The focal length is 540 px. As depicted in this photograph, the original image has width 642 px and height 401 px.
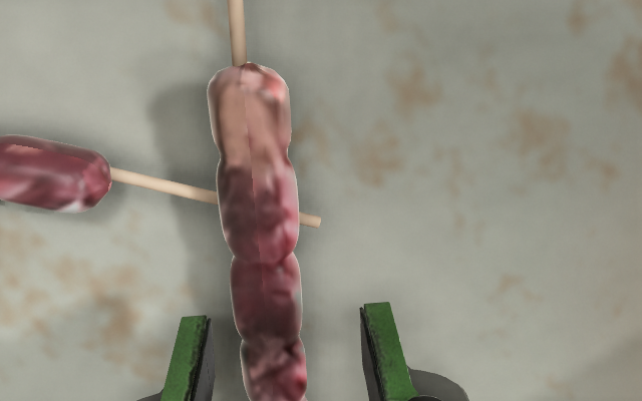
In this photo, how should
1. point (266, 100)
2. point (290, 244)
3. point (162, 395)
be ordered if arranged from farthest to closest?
point (290, 244) → point (266, 100) → point (162, 395)

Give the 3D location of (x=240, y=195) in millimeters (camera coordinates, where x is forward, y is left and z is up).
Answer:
(154, 23, 1)

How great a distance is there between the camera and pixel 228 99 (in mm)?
142

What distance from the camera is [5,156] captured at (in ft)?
0.504

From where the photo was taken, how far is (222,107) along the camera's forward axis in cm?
14.4

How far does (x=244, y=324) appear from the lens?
176 millimetres

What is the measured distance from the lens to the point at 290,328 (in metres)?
0.177

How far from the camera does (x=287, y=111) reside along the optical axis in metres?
0.149

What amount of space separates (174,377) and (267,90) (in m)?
0.076

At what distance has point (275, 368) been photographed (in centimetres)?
18.2

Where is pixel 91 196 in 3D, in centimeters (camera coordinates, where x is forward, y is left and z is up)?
(16.0, 6.8, 0.1)

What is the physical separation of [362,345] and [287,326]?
31 millimetres

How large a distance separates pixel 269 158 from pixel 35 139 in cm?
7.3

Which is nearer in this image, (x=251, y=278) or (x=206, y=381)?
(x=206, y=381)

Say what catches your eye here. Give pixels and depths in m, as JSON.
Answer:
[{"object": "meat skewer", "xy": [243, 136], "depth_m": 0.146}]

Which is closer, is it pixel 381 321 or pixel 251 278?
pixel 381 321

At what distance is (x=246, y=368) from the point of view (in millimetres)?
186

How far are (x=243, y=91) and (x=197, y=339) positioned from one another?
0.066m
